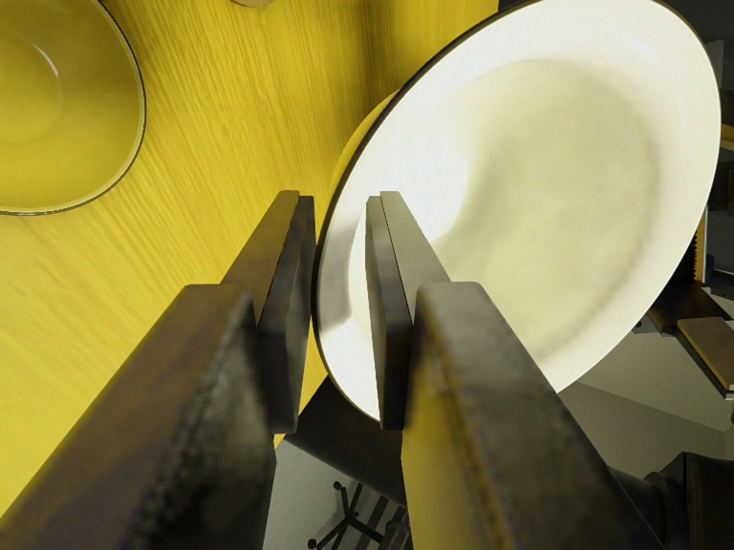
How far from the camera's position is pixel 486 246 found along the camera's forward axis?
0.127 meters

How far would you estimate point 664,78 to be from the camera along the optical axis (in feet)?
0.231

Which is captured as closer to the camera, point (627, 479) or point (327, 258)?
point (327, 258)

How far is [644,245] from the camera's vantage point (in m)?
0.095

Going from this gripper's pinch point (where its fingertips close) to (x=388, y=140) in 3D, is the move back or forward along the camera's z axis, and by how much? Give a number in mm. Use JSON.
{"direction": "back", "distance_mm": 34}

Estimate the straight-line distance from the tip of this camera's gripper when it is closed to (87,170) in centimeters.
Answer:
15.0

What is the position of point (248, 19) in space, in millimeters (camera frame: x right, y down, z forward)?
(-74, -158, 244)

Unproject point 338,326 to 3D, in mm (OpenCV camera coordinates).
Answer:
(-5, 9, 70)

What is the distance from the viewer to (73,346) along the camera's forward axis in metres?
0.204

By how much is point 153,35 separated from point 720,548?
0.573 meters

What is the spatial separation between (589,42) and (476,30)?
0.97 inches

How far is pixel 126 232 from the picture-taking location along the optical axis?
0.698ft

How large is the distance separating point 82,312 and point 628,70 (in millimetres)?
242

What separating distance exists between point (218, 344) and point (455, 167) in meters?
0.100

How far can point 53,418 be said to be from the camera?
0.205 m

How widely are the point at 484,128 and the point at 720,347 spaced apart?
6.10 inches

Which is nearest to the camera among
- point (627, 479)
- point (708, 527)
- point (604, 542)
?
point (604, 542)

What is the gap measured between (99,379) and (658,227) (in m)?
0.263

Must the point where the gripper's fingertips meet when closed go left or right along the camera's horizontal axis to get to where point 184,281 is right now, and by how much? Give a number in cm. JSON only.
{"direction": "left", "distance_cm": 11.2}

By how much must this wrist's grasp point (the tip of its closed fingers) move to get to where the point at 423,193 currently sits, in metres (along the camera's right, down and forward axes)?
(0.023, -0.015, 0.028)

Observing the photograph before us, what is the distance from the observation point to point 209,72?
23.1 cm

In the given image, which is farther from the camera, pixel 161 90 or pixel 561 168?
pixel 161 90

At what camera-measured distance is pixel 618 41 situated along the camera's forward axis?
63 mm

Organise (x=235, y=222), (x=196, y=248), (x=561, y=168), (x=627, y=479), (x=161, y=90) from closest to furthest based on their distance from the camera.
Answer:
(x=561, y=168)
(x=161, y=90)
(x=196, y=248)
(x=235, y=222)
(x=627, y=479)

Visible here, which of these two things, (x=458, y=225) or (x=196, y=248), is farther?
(x=196, y=248)

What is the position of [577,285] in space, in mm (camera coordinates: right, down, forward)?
(58, 3, 107)

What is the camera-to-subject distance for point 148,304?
0.236m
